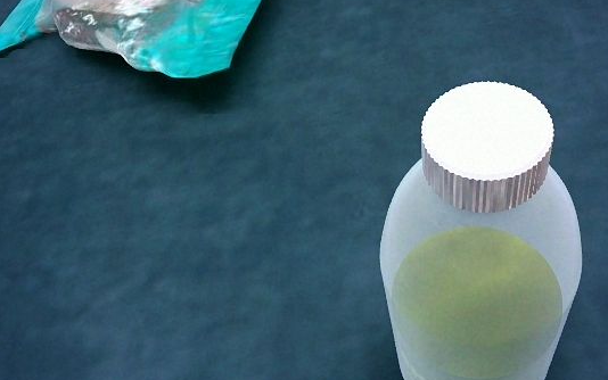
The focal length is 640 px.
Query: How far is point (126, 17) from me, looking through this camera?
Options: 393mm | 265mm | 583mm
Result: 393mm
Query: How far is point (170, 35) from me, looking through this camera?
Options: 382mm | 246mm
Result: 382mm
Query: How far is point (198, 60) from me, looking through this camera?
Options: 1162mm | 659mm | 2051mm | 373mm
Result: 373mm
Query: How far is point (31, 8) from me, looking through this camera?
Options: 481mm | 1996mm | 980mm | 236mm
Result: 481mm
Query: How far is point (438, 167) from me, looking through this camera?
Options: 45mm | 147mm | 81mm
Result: 147mm
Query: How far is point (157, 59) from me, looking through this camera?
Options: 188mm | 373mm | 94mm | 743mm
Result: 373mm
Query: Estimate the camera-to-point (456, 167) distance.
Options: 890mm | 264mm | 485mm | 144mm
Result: 144mm
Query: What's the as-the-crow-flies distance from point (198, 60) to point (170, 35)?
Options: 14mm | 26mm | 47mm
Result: 26mm
